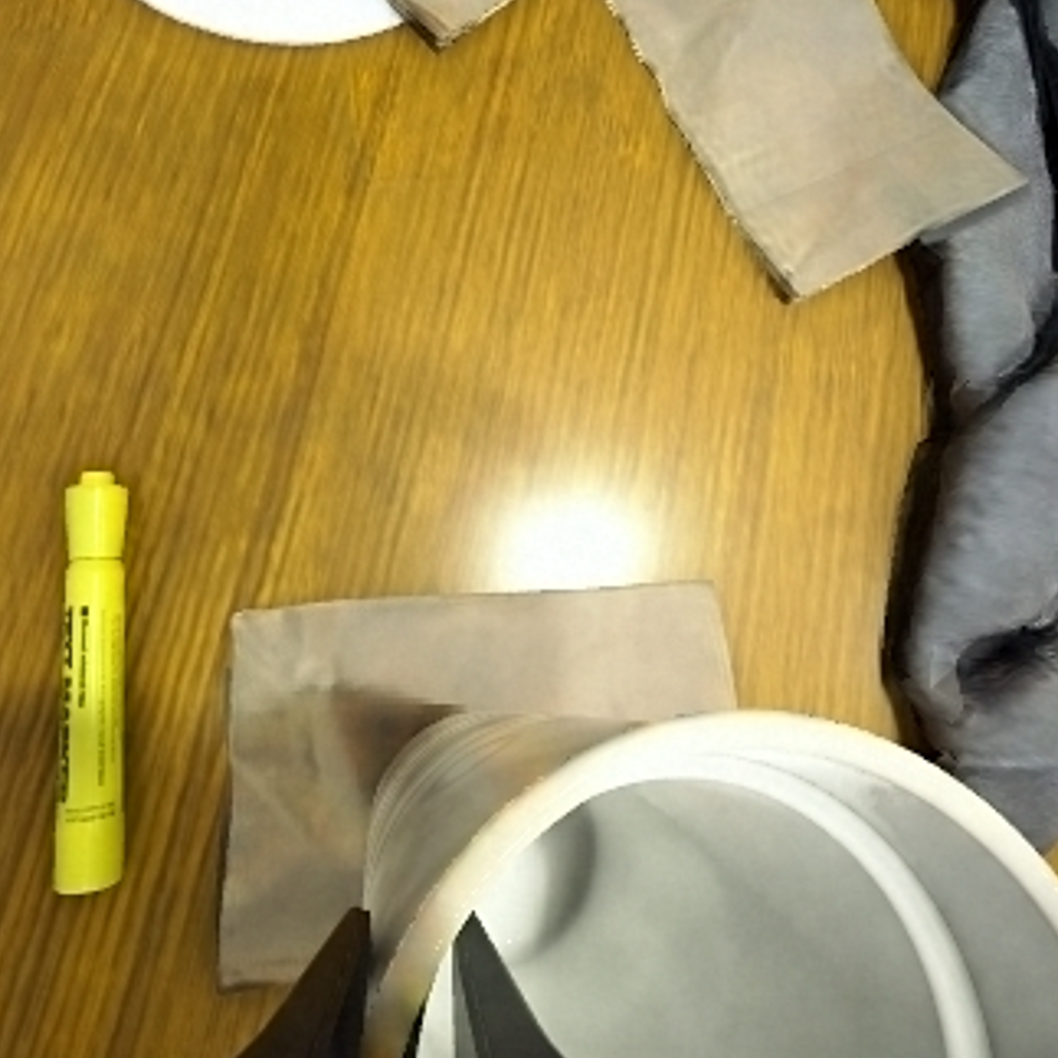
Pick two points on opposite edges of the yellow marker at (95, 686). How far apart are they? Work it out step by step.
True size ≈ 9.3 cm
Edge pixels: (87, 893), (101, 557)
Apparent size = sqrt((101 - 87)^2 + (893 - 557)^2) = 336 px
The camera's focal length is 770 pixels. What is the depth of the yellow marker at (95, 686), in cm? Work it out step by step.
Distance = focal length * true size / apparent size = 770 * 9.3 / 336 = 21.3 cm
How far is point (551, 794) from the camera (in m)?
0.082
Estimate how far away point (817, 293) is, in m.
0.293
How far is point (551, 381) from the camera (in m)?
0.277
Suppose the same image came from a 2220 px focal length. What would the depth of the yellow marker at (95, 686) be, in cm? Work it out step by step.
Distance = focal length * true size / apparent size = 2220 * 9.3 / 336 = 61.4 cm
